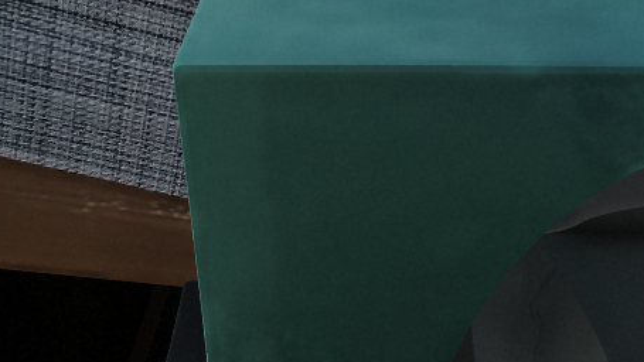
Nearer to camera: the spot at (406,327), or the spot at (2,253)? spot at (406,327)
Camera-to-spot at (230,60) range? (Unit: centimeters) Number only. 9.9
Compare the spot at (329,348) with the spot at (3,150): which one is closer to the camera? spot at (329,348)
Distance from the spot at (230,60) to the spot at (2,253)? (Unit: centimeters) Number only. 35.7
